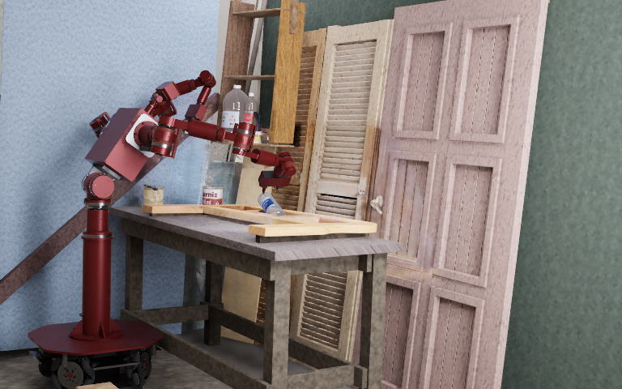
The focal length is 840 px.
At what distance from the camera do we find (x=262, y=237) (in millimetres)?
3328

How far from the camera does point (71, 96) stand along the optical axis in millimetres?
4371

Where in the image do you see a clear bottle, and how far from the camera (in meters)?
(253,107), 4.648 meters

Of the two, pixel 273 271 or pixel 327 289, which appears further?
pixel 327 289

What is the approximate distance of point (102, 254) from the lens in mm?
3858

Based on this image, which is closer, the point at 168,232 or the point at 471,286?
the point at 471,286

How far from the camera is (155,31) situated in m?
4.605

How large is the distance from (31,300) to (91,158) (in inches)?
37.07

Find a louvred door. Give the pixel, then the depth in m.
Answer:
[364,94], 4.179 m

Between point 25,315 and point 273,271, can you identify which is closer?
point 273,271

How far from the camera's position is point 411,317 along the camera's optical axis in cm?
371.8

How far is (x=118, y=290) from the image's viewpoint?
4627mm

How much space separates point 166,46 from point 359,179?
1391 mm

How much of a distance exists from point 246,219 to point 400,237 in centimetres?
71.9

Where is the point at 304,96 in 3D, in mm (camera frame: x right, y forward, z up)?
(-38, 4623, 542)

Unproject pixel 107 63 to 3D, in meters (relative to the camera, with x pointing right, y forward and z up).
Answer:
(-1.084, 4.465, 0.696)

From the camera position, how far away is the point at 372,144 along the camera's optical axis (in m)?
4.062

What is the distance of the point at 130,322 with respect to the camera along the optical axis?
13.751ft

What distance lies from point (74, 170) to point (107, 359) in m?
1.119
